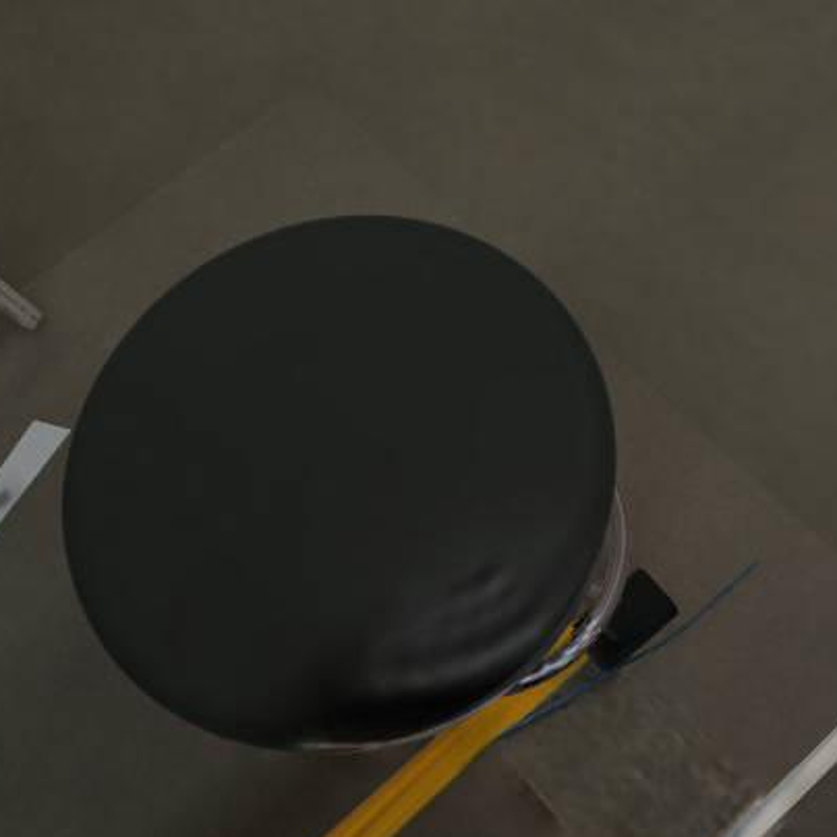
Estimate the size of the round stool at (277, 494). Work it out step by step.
Physical size ≈ 29.9 cm
Endpoints: (62, 527), (617, 443)
Size in the image = √((617 - 62)² + (527 - 443)²) = 561 px
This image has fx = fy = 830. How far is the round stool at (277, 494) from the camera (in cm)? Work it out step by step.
Distance = focal length · physical size / size in the image = 830 · 29.9 / 561 = 44.2 cm
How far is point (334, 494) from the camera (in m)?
0.431
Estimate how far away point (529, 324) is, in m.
0.467
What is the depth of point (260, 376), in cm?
46.3
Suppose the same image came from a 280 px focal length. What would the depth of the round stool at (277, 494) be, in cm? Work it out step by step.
Distance = focal length · physical size / size in the image = 280 · 29.9 / 561 = 14.9 cm
